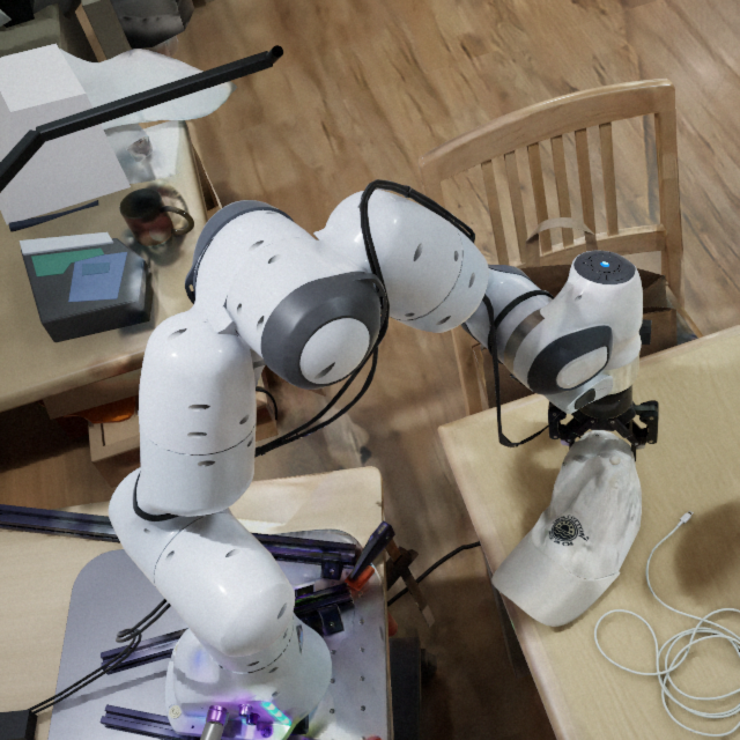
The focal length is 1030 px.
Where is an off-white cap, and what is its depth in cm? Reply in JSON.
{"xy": [572, 532], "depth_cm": 132.2}
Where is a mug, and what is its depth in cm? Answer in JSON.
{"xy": [153, 230], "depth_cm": 234.3}
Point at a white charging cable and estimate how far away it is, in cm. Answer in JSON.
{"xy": [695, 630], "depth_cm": 128.0}
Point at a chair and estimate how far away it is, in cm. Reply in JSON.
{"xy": [481, 139], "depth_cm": 178.6}
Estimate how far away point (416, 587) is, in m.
1.610
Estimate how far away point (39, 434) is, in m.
2.711
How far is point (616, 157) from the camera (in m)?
2.931
